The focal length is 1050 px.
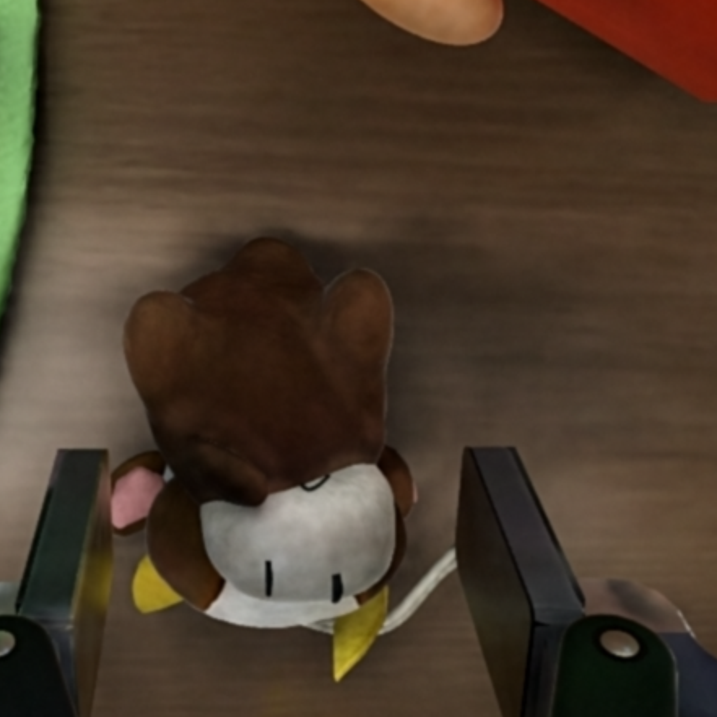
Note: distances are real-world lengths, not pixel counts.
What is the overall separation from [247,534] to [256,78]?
0.08 meters

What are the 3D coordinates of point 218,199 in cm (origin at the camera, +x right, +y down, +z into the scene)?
(-2.5, -2.8, 18.3)

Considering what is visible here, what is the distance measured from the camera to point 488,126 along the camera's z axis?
18.5 centimetres

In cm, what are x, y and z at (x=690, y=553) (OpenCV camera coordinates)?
(5.9, 3.4, 20.9)

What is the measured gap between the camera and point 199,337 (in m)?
0.16

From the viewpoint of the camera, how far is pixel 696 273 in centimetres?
19.6

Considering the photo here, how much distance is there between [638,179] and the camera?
0.626 feet

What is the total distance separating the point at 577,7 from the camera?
161 millimetres

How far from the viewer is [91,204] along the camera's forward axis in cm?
18.0

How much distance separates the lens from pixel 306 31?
0.582ft

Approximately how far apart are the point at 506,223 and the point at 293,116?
0.139ft

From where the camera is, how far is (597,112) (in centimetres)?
18.7

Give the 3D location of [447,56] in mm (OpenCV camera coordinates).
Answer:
(16, -53, 181)

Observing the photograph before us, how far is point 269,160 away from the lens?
18.2 centimetres
